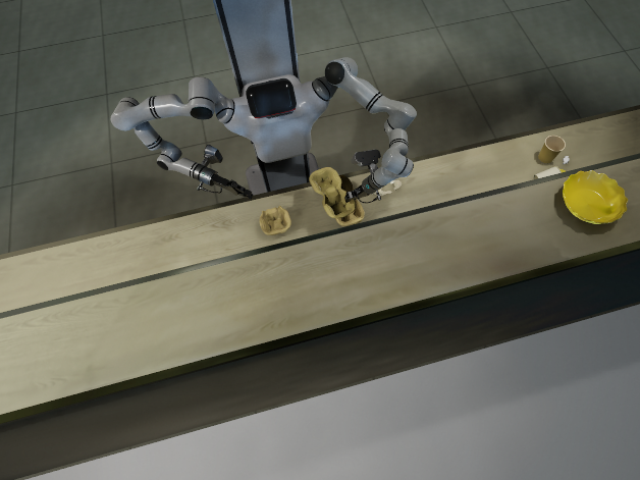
[INFO] 3D distance between the yellow bowl at (600, 205) and the tan cup carrier at (336, 211): 0.86 m
[INFO] the surface at (198, 93) or the tan cup carrier at (336, 211) in front: the surface at (198, 93)
[INFO] the surface at (292, 123) range from camera: 1.56 m
[INFO] farther item, the surface at (157, 410) vs the yellow bowl at (600, 205): the surface at (157, 410)
[INFO] more distant of the surface at (39, 404) / the surface at (581, 175): the surface at (581, 175)
[INFO] the surface at (256, 286) camera distance: 1.34 m
[INFO] depth reading for the surface at (191, 307): 1.33 m
[INFO] true distance the surface at (292, 123) to the surface at (198, 93): 0.32 m
